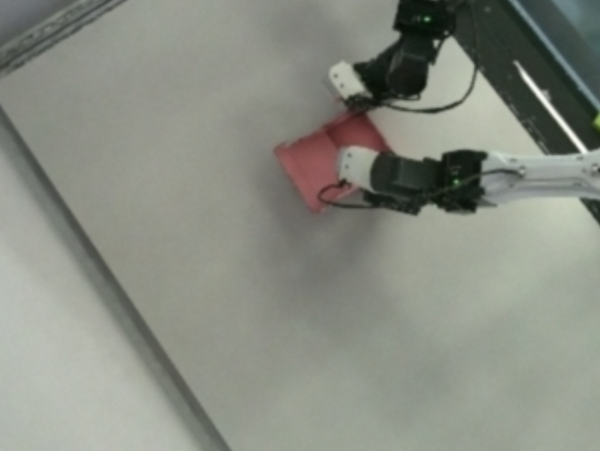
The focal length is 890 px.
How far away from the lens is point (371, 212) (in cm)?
149.5

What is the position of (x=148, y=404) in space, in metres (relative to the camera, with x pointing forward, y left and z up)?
(1.278, 0.207, -0.245)

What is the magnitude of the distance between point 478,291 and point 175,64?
64.2 centimetres

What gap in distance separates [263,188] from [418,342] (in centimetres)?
35.9

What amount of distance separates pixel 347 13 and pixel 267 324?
554 millimetres

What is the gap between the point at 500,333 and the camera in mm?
1458

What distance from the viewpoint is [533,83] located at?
1.52 meters

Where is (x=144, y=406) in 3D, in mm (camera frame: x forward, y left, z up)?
(1242, 206, -240)

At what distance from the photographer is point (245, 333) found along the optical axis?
1.47 meters

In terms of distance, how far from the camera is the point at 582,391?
144.0 centimetres

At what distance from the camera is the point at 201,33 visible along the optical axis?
1552 millimetres

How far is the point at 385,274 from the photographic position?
1478 millimetres

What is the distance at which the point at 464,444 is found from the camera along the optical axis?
56.39 inches

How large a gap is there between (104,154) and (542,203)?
741 mm

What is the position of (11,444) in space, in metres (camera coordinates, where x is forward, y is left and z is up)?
(0.708, 0.215, -0.163)

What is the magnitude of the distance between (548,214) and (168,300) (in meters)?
0.64

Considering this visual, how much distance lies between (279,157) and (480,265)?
377mm

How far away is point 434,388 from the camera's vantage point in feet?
4.75
